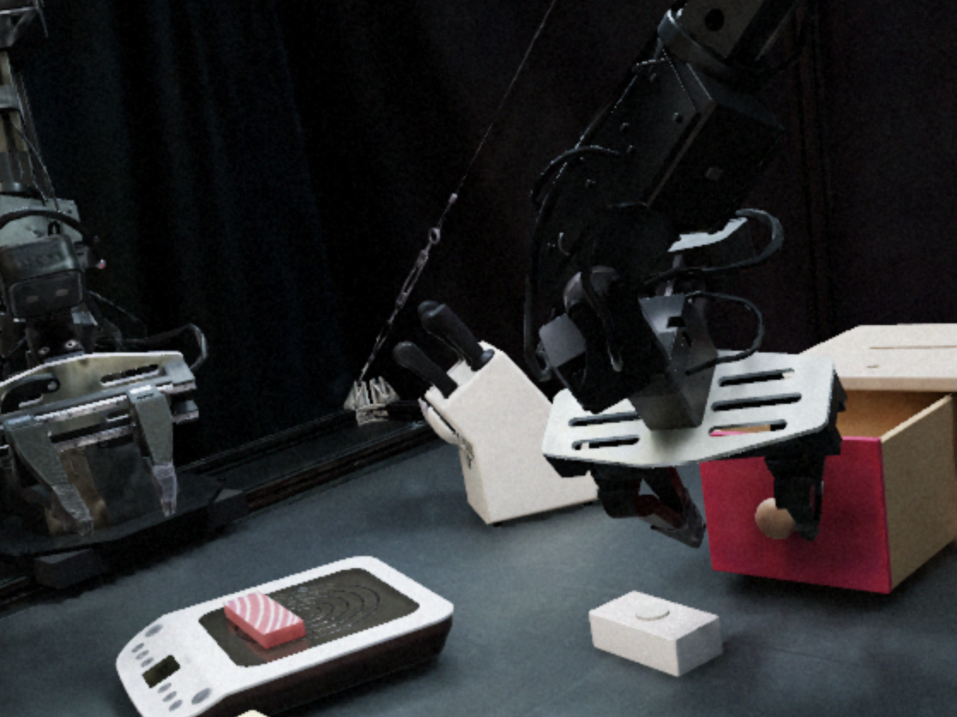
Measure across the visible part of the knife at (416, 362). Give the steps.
Physical size ≈ 5.6 cm
Edge pixels: (397, 345), (451, 394)
Apparent size = √((451 - 397)² + (394 - 345)²) = 73 px
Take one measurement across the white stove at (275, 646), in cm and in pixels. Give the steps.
Physical size ≈ 18.8 cm
Edge pixels: (127, 693), (439, 596)
Apparent size = √((439 - 127)² + (693 - 596)²) = 327 px
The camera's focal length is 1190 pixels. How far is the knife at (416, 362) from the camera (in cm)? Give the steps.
Depth = focal length · physical size / apparent size = 1190 · 5.6 / 73 = 91.3 cm
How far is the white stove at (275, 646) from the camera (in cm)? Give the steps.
Depth = focal length · physical size / apparent size = 1190 · 18.8 / 327 = 68.4 cm
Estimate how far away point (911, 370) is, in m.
0.723
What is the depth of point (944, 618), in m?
0.642
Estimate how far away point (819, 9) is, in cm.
91.0
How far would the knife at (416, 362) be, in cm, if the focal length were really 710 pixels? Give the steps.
Depth = focal length · physical size / apparent size = 710 · 5.6 / 73 = 54.5 cm
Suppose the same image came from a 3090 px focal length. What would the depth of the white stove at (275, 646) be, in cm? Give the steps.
Depth = focal length · physical size / apparent size = 3090 · 18.8 / 327 = 177.7 cm
